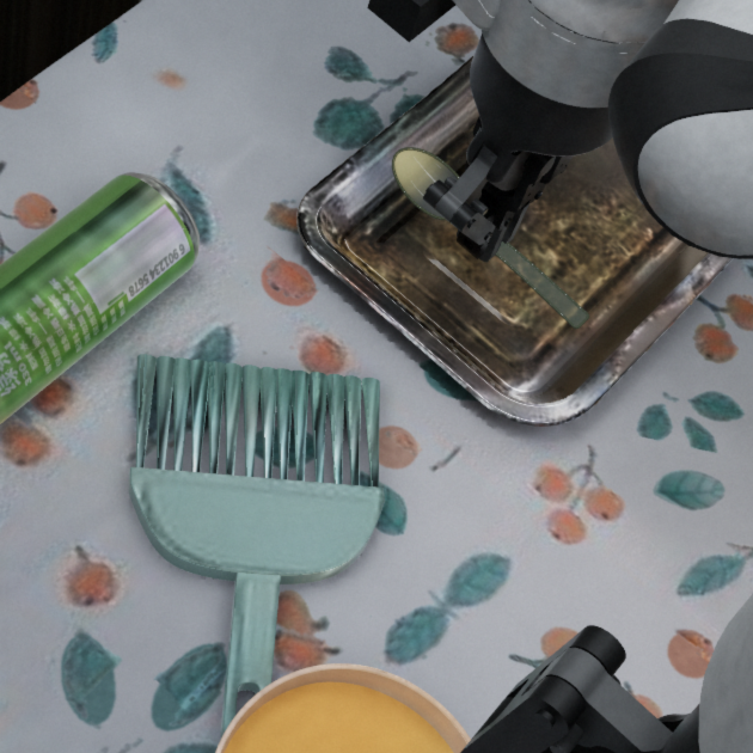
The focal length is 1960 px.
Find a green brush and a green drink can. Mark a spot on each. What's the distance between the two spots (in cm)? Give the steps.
Green brush: at (293, 538), depth ≈ 90.3 cm
Green drink can: at (112, 240), depth ≈ 91.3 cm
Gap across the image ≈ 16.1 cm
Depth gap = 91.3 - 90.3 = 1.0 cm
Distance = √(gap across the image² + depth gap²) = √(16.1² + 1.0²) = 16.1 cm
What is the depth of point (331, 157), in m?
1.04
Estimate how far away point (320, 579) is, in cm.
90.5
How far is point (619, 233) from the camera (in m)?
1.05
